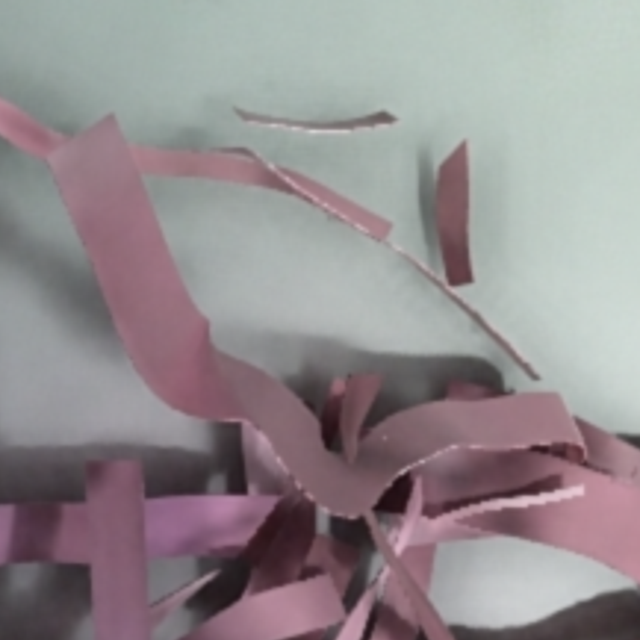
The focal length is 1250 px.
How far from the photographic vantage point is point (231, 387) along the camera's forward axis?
13.9 centimetres

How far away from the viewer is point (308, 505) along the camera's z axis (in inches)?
7.48

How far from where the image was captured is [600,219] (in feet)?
0.658

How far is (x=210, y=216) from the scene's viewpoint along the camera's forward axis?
0.642 feet

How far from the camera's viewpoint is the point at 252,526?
7.07 inches

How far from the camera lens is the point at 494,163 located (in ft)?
0.654

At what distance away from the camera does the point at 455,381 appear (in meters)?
0.192

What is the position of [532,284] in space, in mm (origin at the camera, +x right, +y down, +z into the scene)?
(33, -5, 199)

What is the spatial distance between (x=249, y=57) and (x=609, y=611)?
0.340 ft

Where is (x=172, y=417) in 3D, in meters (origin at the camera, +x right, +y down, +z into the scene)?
(-0.023, 0.015, 0.194)

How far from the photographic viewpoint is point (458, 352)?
7.81 inches

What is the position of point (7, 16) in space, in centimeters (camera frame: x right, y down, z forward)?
(-4.8, -4.6, 19.4)

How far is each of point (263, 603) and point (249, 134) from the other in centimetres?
7.3

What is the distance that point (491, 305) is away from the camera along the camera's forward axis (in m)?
0.199
